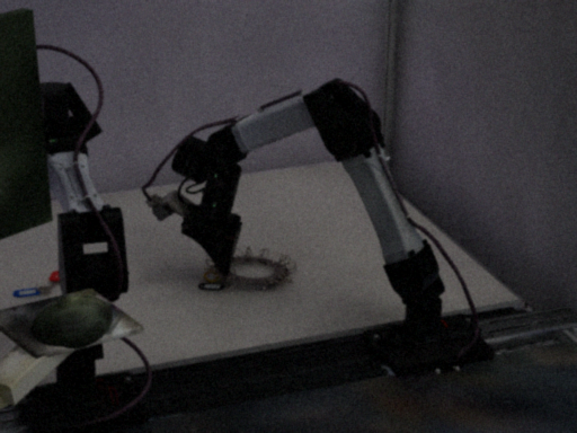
I need to know which of the surface at (228,40) and the surface at (327,344) is farther from the camera. the surface at (228,40)
Less than 260 centimetres between the lens and the surface at (460,112)? Return a boolean. false
What's the distance to the surface at (140,314) from the camera position? Round it. Don't use digits. three hundred eight centimetres
What distance is there between the oval ring plate seen at (282,273) and the surface at (304,64)? Round it. Don't use digits. fifty-nine centimetres
between the surface at (362,396) and the surface at (357,8) which is further from camera the surface at (357,8)
i need the depth for the oval ring plate seen at (282,273)
Round it. Don't use digits. three hundred twenty-two centimetres
What's the range from the camera to the surface at (304,64)? Round it. Don't use digits. three hundred sixty-three centimetres
